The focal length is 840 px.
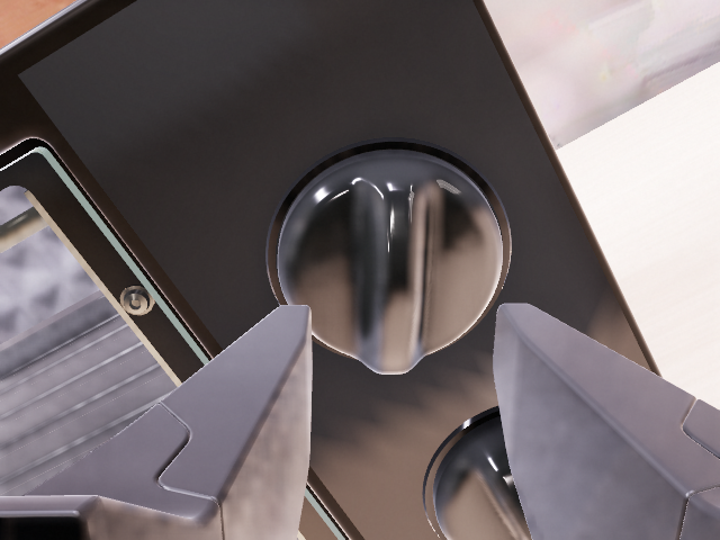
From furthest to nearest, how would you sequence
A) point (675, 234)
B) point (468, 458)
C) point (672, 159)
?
point (672, 159), point (675, 234), point (468, 458)

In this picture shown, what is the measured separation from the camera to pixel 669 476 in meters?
0.065

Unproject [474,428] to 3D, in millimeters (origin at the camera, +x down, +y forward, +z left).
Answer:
(29, 152, -21)

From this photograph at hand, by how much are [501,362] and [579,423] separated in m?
0.028

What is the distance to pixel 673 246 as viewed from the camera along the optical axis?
1.109 feet

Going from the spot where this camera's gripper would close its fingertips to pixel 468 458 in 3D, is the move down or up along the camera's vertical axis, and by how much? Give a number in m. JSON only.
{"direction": "down", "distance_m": 0.024}

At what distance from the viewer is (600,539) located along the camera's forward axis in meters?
0.078

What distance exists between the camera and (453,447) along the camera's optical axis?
0.154 metres

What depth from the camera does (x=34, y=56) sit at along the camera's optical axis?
121mm

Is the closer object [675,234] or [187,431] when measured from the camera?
[187,431]

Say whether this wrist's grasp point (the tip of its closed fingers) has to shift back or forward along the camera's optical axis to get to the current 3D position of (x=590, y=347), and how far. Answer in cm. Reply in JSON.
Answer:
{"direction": "back", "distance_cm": 2.1}

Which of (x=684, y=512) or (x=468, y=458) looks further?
(x=468, y=458)

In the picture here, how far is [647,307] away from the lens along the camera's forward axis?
1.036 ft

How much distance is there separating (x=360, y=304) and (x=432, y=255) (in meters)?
0.013

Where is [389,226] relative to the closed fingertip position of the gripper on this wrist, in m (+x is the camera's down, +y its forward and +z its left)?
(-0.016, 0.006, 0.002)

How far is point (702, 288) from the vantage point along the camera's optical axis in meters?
0.308

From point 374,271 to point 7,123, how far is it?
0.059 metres

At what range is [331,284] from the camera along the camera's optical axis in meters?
0.131

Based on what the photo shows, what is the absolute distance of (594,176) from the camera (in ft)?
1.379

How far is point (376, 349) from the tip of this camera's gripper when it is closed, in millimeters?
16

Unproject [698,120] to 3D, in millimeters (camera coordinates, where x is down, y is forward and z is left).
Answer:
(-73, 411, -165)

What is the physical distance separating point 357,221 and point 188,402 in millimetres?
54

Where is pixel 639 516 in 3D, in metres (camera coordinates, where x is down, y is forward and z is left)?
(0.021, 0.070, -0.023)

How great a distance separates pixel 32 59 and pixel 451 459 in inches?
3.79

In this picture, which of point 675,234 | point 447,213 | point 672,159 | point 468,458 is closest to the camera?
point 447,213

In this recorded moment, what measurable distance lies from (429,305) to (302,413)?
0.043 meters

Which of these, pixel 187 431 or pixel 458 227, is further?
pixel 458 227
